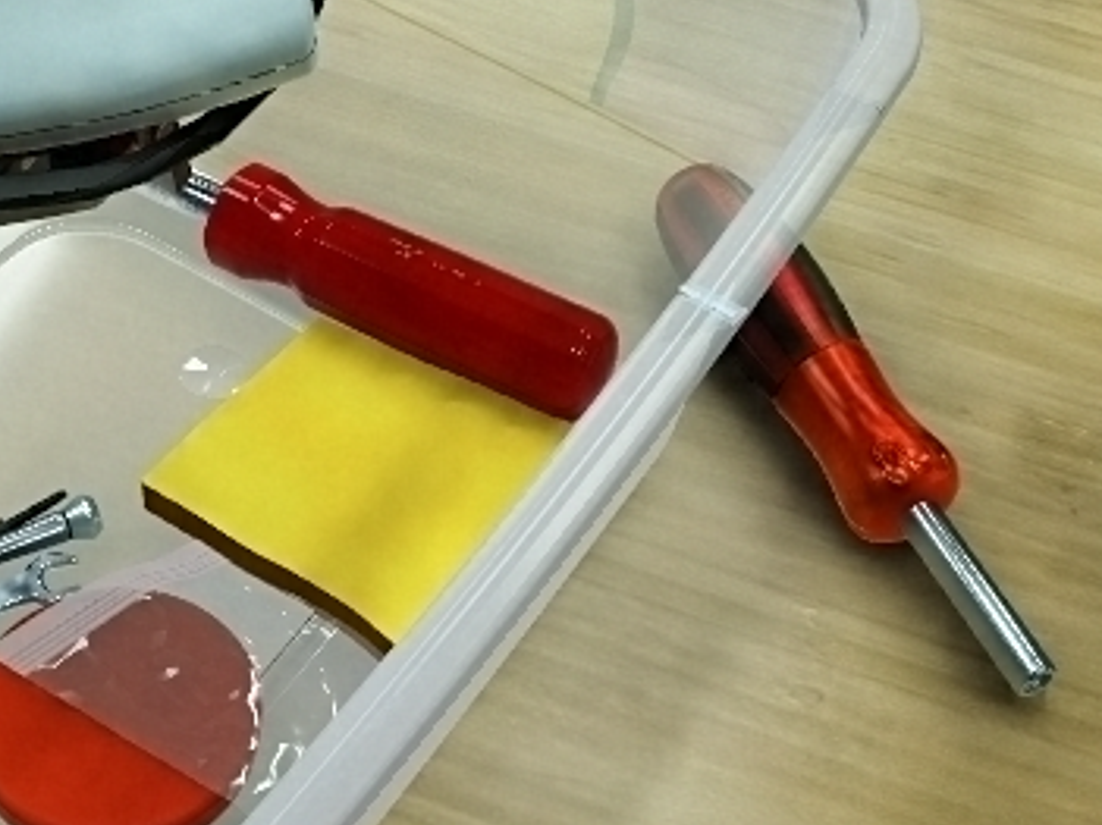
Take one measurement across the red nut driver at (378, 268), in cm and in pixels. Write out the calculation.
True size ≈ 2.8 cm
Edges: (352, 328), (397, 226)
Apparent size = √((397 - 352)² + (328 - 226)²) = 111 px
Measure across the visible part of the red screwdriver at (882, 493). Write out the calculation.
True size ≈ 2.9 cm
Edges: (845, 520), (947, 448)
Apparent size = √((947 - 845)² + (520 - 448)²) = 125 px
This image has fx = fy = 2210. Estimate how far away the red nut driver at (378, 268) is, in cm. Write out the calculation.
Distance from the camera = focal length × true size / apparent size = 2210 × 2.8 / 111 = 55.7 cm
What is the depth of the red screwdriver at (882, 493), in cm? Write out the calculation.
Distance from the camera = focal length × true size / apparent size = 2210 × 2.9 / 125 = 51.3 cm
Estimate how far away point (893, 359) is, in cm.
56.7
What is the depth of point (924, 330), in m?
0.575
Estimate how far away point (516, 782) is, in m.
0.475
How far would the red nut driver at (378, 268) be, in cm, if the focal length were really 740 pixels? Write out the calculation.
Distance from the camera = focal length × true size / apparent size = 740 × 2.8 / 111 = 18.7 cm
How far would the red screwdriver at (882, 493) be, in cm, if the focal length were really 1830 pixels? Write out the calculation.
Distance from the camera = focal length × true size / apparent size = 1830 × 2.9 / 125 = 42.5 cm
